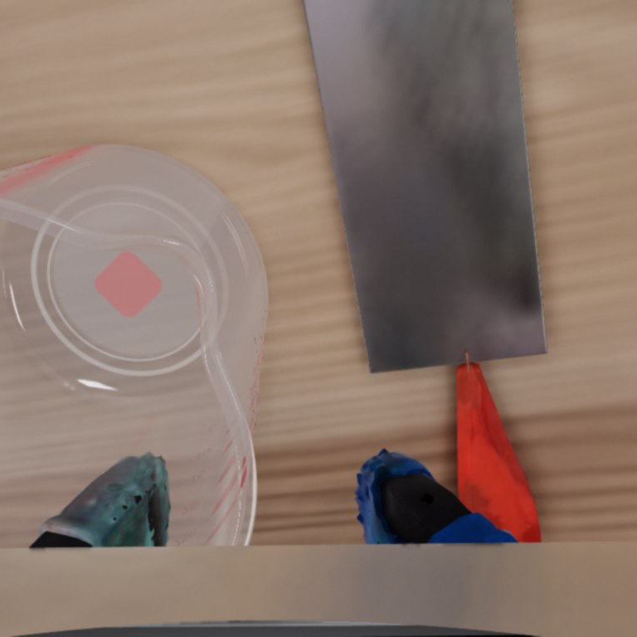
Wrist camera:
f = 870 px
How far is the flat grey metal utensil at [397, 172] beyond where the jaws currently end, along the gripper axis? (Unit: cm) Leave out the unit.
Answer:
7.9
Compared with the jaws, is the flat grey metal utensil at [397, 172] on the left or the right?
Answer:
right
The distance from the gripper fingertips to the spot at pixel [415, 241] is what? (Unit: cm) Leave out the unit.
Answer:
8.3
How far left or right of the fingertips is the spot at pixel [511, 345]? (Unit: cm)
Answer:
right by 6.0
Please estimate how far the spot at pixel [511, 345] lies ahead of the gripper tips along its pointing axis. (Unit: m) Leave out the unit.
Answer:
0.063
